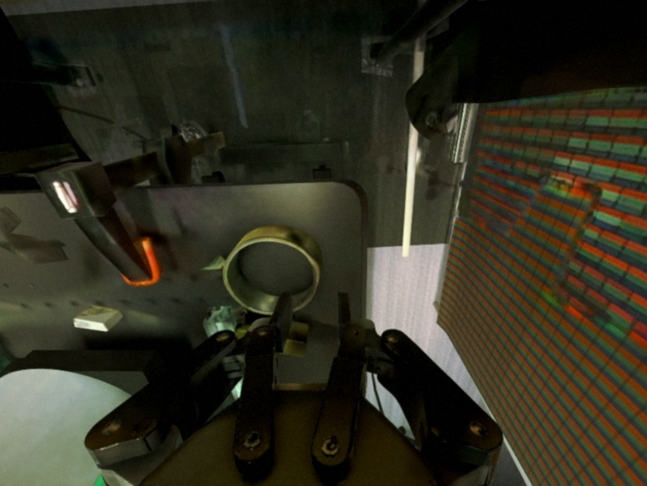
TCP line-up move for point [105, 244] = left by 14.9 cm, up by 3.7 cm
jaw alignment to point [39, 242] = left by 25.0 cm, up by 2.4 cm
lateral move to align with the short round cylinder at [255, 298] = left by 6.2 cm
fingertips to the short round cylinder along approach axis = 5.7 cm
point [238, 282] separation from fingertips = 9.3 cm
axial distance tip to point [105, 244] = 1.5 cm
